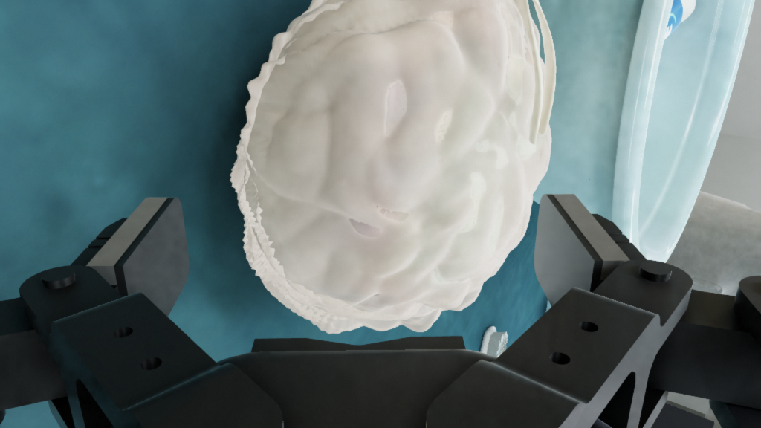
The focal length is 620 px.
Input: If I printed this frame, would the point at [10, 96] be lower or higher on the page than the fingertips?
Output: Higher.
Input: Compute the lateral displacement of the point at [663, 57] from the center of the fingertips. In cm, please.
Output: 20.7 centimetres to the right.
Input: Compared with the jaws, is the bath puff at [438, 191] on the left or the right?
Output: Right.
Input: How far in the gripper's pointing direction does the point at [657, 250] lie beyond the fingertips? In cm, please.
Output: ~17.6 centimetres.
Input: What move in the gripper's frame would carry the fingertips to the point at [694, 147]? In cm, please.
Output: 22.2 centimetres to the right, 6.0 centimetres down, 25.6 centimetres forward.
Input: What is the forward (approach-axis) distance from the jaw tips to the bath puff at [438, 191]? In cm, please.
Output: ~0.6 centimetres.
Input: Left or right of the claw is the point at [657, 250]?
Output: Right.
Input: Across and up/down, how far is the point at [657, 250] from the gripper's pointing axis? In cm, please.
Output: 16.9 centimetres to the right, 9.8 centimetres down.
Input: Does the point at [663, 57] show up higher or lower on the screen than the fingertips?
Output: Higher.
